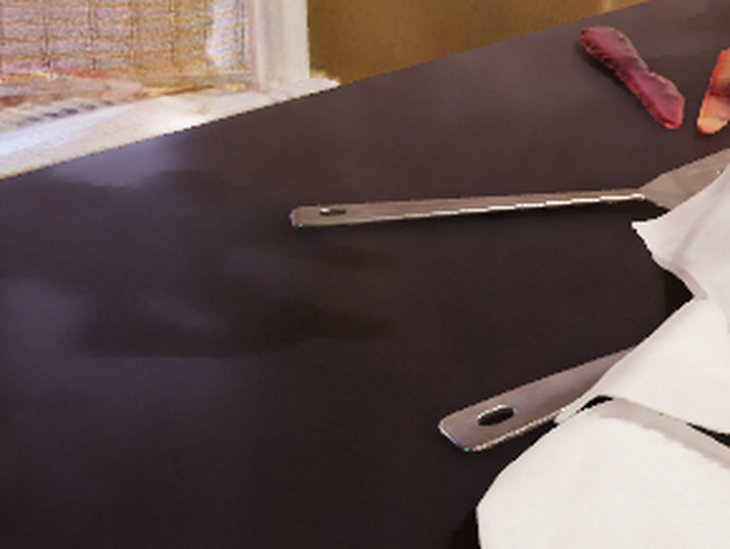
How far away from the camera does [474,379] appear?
34.9 cm

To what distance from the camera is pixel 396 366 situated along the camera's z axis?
35.7 centimetres

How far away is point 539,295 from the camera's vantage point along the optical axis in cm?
39.9

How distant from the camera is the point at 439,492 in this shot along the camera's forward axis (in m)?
0.297

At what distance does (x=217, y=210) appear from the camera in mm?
473

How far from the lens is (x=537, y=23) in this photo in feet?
5.580

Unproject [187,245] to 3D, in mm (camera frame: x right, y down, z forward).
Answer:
(-69, -11, 442)

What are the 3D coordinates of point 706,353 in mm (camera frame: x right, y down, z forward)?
(105, 24, 317)

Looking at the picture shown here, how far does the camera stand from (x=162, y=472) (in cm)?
31.1

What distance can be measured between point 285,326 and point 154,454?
0.080 m

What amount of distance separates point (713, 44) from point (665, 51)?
0.045m

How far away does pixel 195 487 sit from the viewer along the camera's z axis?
30.4 centimetres
